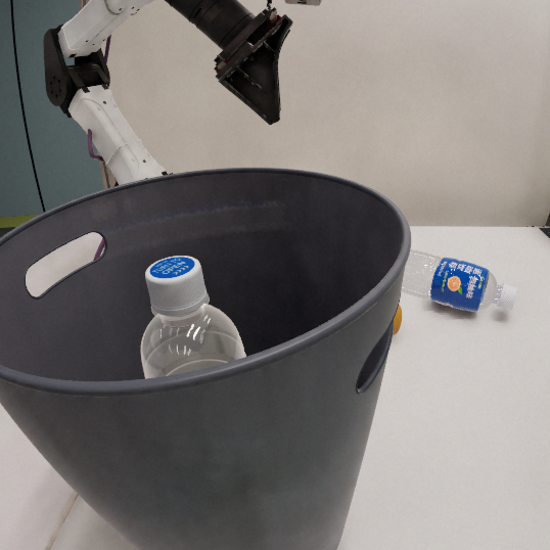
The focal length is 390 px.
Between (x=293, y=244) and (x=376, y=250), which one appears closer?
(x=376, y=250)

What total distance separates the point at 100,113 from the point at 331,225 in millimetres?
458

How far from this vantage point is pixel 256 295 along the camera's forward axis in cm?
27.3

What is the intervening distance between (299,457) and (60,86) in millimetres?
602

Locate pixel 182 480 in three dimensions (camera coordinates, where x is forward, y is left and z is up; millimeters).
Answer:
(97, 26, -58)

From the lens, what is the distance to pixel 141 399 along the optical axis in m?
0.077

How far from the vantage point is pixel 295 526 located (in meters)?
0.142

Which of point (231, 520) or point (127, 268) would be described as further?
point (127, 268)

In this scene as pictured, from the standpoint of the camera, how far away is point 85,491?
0.374 ft

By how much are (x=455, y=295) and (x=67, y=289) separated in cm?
44.0

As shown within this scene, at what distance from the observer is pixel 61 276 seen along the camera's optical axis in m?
0.667

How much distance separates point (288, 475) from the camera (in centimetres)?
11.4

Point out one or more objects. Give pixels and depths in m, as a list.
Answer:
- clear plastic bottle (477, 291): 0.451 m
- dark grey bin (301, 417): 0.100 m

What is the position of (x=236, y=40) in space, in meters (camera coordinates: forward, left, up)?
(0.371, 0.043, 0.255)

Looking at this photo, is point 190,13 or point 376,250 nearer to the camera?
point 376,250

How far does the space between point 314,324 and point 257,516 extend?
148mm

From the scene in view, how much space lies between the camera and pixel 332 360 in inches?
3.77

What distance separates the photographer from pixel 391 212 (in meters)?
0.159
